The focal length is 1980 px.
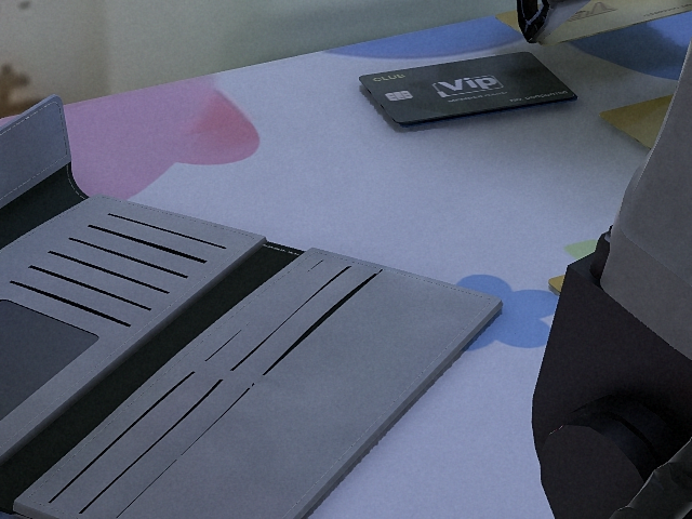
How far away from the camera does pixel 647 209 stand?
407 millimetres

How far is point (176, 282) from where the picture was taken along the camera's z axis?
29.21 inches

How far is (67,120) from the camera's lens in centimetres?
88.5

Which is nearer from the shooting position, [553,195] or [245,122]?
[553,195]

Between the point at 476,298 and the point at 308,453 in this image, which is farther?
the point at 476,298

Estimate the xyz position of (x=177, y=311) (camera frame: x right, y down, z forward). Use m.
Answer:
(-0.062, 0.019, 0.727)

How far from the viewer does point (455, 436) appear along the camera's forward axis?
66.1 cm

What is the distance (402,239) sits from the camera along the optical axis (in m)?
0.783

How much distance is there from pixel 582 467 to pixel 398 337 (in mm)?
285

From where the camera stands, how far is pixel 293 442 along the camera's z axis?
64.9 centimetres

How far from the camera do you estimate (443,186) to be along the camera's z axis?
82.3 centimetres

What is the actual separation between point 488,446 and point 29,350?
0.167m

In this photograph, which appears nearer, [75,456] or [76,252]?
[75,456]

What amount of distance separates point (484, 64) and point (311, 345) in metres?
0.264

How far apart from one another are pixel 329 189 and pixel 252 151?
0.050 metres

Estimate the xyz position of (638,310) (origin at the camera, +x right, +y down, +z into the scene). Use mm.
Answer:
(61, 11, 415)

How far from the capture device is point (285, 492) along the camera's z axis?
0.626 meters
